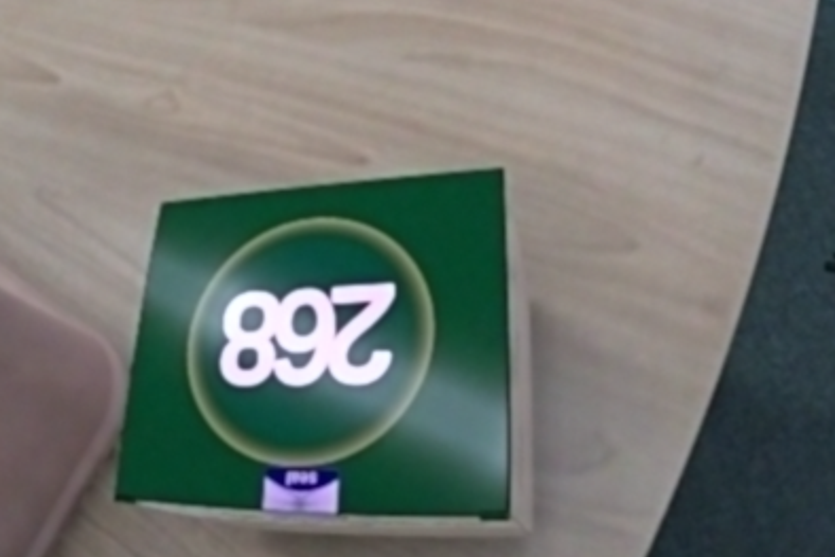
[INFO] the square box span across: 3.5 in
